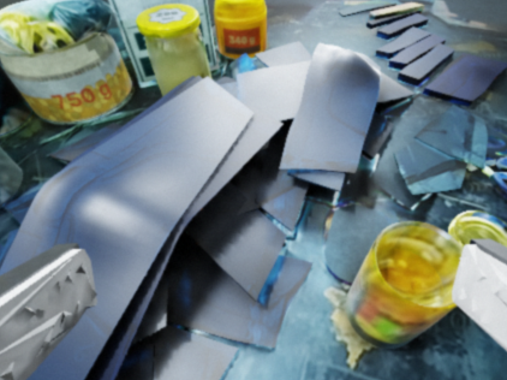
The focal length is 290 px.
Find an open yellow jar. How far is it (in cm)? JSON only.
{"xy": [383, 294], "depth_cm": 17.9}
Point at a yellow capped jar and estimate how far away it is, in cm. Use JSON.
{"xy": [238, 23], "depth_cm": 46.4}
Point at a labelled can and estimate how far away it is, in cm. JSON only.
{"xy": [58, 85], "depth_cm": 37.1}
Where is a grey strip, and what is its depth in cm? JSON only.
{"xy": [411, 37], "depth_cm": 52.9}
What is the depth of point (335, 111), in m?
0.313
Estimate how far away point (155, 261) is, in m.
0.195
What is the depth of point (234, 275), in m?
0.243
